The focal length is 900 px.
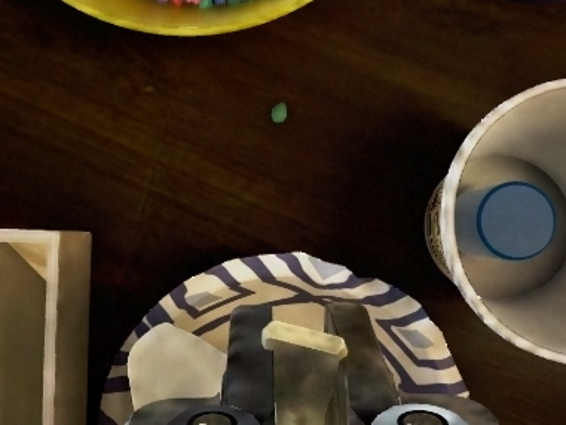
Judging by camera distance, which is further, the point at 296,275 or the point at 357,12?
the point at 357,12

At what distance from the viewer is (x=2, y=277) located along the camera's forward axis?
0.39 metres

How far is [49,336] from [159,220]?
8.3 centimetres

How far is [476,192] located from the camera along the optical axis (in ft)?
1.15

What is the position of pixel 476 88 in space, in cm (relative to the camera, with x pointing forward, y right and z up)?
(39.4, 8.4, 5.4)

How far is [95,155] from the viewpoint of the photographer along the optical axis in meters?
0.39

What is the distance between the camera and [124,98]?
39.1 centimetres

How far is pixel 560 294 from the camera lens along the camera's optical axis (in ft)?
1.18

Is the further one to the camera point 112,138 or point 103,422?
point 112,138

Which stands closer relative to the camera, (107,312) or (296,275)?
(296,275)

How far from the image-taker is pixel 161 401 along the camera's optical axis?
0.12m

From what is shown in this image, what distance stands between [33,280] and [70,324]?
0.04m

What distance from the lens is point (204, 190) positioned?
39.1 cm

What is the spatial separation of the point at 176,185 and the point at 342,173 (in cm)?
7.3

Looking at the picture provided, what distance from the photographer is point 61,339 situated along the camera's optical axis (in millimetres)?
335

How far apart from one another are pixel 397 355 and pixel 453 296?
0.04m

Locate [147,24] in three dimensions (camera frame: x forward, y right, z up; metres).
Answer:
(0.327, -0.049, 0.069)
